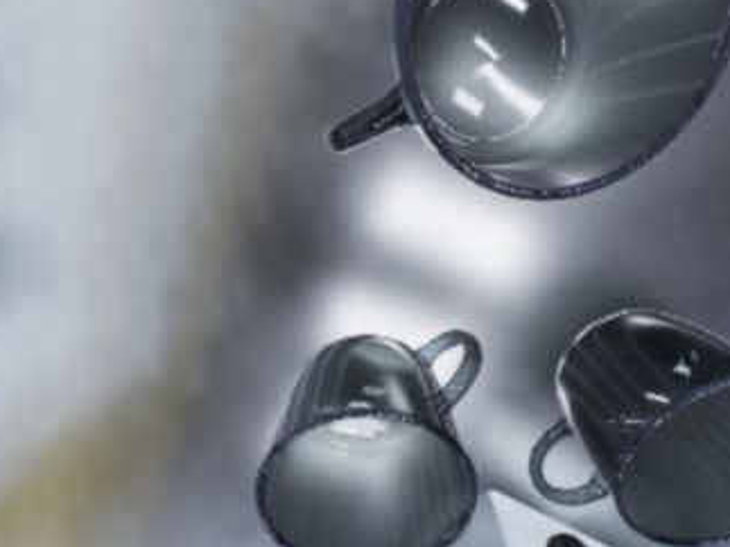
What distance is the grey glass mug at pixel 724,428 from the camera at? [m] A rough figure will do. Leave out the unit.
0.12
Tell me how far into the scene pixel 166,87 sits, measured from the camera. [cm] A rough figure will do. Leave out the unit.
12
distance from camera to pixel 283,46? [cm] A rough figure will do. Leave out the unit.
12
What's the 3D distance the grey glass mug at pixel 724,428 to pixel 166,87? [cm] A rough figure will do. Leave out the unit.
19
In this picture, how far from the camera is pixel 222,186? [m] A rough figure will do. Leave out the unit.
0.13
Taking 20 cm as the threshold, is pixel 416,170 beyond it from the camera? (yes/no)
no
